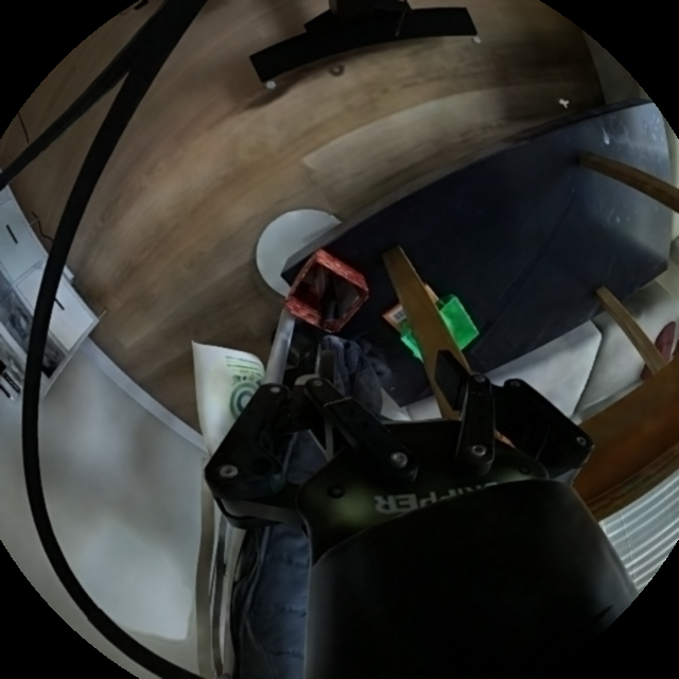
[request] Where along the depth axis is pixel (x=587, y=431), counting from the camera?
[reply] That's 137 millimeters.
[request] How much distance separates the camera from the red container located at (x=298, y=288)?
[reply] Estimated at 595 millimeters.
[request] depth from camera for pixel (x=464, y=263)
[reply] It's roughly 542 millimeters from the lens.
